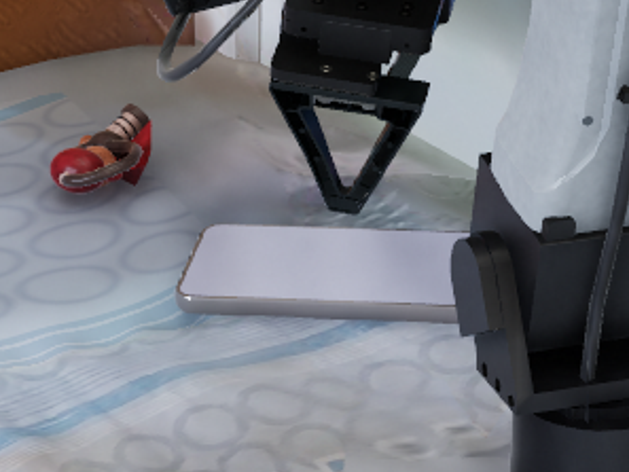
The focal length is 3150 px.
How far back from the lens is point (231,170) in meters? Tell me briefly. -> Point (231,170) is at a depth of 1.58 meters.
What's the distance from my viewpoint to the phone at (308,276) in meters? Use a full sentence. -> The distance between the lens and the phone at (308,276) is 1.46 meters.
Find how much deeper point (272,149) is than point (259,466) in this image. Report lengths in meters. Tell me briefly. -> Relative to point (259,466), point (272,149) is further back by 0.30 meters.
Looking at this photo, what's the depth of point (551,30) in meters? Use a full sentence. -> The distance between the camera and point (551,30) comes out to 1.14 meters.
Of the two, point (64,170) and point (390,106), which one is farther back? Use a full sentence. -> Between point (64,170) and point (390,106), the greater distance from the camera belongs to point (64,170).
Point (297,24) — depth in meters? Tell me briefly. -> The image puts point (297,24) at a depth of 1.35 meters.
